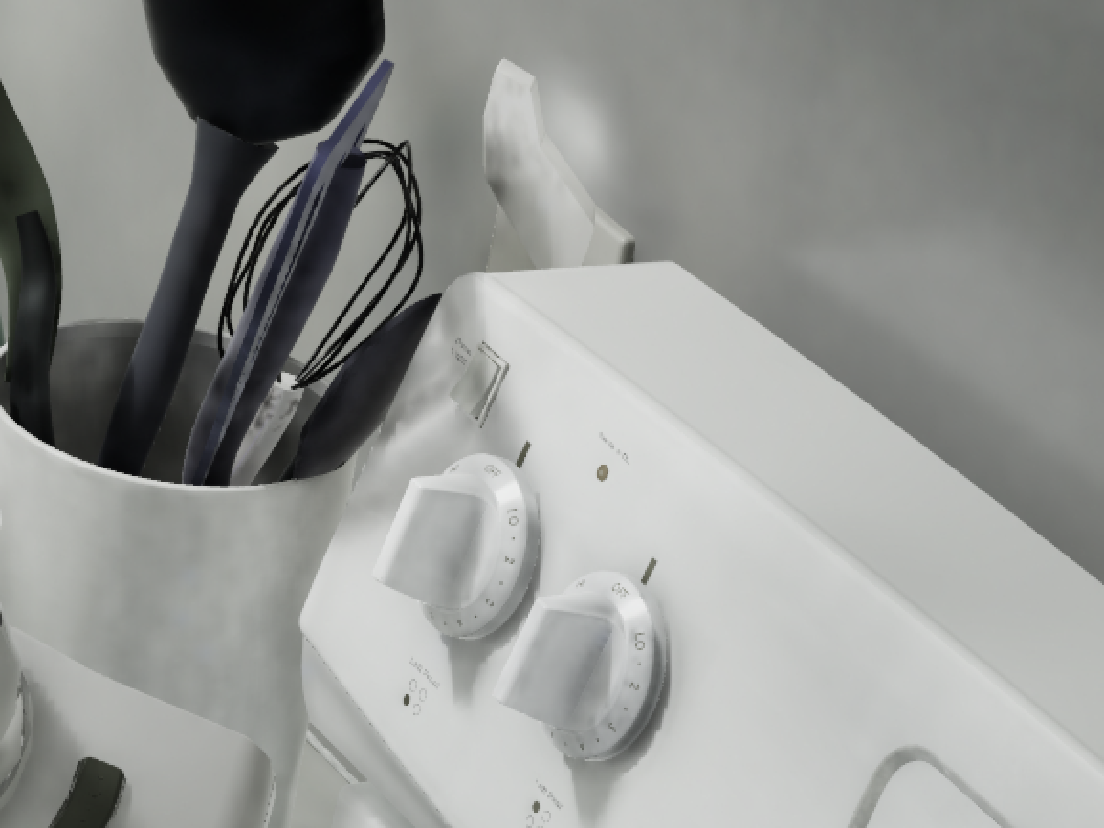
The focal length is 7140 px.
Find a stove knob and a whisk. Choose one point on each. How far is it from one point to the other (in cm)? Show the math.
Stove knob: pixel (490, 519), depth ≈ 206.5 cm
Whisk: pixel (280, 406), depth ≈ 220.3 cm
Offset across the image ≈ 6.8 cm
Depth offset = 220.3 − 206.5 = 13.8 cm
Straight-line distance = √(offset across the image² + depth offset²) = √(6.8² + 13.8²) = 15.4 cm
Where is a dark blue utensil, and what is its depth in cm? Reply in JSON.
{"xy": [266, 318], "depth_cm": 211.1}
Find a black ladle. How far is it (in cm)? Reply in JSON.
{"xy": [255, 50], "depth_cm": 217.5}
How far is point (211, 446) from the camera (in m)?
2.148
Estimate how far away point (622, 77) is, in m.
2.196
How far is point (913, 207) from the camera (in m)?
2.065
